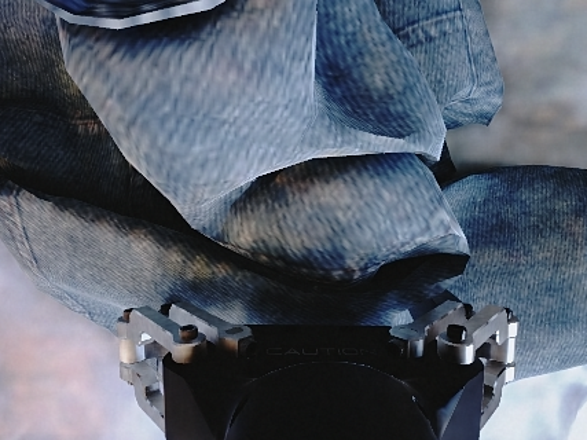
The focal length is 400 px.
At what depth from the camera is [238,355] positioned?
115mm

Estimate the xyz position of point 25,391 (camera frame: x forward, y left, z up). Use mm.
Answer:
(255, 172, -110)

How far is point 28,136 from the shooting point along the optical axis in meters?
0.19

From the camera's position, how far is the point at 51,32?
20.0 centimetres

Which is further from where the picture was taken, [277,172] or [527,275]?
[527,275]

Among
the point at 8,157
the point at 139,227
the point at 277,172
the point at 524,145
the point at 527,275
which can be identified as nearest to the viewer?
the point at 277,172

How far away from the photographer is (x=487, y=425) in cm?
28.1

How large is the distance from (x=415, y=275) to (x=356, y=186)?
4.4 centimetres

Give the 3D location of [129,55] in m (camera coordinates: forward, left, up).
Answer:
(0.087, 0.036, 0.036)

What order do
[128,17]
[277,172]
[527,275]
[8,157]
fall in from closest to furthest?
[128,17]
[277,172]
[8,157]
[527,275]

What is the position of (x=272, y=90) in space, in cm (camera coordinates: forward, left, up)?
(9.6, 0.5, 3.1)

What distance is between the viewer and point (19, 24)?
0.657 feet

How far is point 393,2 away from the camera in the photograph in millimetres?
199

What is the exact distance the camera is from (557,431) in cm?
30.1

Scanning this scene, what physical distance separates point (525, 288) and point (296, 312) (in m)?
0.15

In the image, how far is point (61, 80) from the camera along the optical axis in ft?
0.68

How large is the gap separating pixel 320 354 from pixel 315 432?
53 millimetres

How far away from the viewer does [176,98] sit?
3.47 inches

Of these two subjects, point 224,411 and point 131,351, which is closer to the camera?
point 224,411

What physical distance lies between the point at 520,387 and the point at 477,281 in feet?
0.41

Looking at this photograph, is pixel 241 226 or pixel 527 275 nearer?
pixel 241 226

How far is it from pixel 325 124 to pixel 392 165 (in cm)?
3.4

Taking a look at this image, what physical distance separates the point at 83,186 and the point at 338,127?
14.5cm
